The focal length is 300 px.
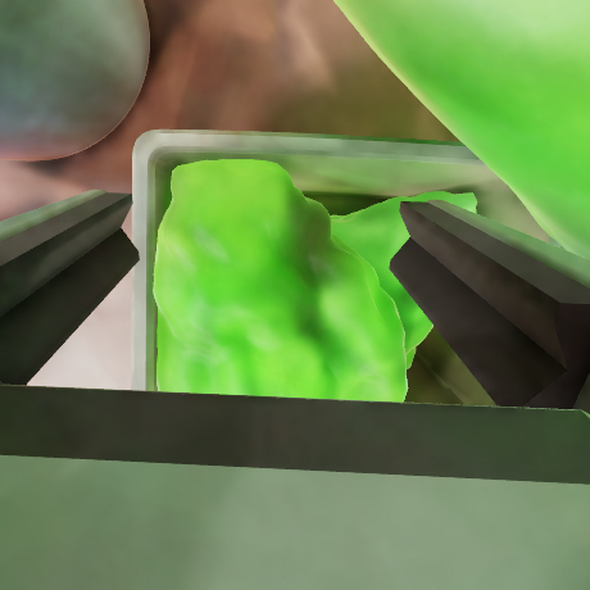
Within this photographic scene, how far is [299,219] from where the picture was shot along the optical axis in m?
0.136

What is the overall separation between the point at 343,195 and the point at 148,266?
0.160 metres

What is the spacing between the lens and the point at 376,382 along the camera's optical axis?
0.498 ft

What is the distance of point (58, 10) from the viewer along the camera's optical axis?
3.44 inches

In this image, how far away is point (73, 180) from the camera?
20.7 centimetres

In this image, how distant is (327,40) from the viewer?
0.642 feet

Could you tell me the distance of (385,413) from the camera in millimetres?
26

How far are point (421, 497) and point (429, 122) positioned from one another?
10.97 inches

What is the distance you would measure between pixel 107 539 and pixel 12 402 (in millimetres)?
13

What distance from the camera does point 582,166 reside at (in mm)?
80

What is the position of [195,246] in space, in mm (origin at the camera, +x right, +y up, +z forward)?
(-44, 25, 121)

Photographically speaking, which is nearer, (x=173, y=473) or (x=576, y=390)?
(x=173, y=473)

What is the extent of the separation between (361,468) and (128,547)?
13 mm

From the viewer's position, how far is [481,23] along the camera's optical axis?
5.6cm

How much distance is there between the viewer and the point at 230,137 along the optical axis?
110mm

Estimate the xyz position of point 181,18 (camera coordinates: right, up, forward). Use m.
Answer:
(-0.091, 0.221, 0.174)

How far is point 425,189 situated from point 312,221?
102mm

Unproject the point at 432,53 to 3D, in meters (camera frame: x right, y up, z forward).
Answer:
(0.037, 0.068, 0.072)

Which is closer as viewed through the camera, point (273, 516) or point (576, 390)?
point (273, 516)
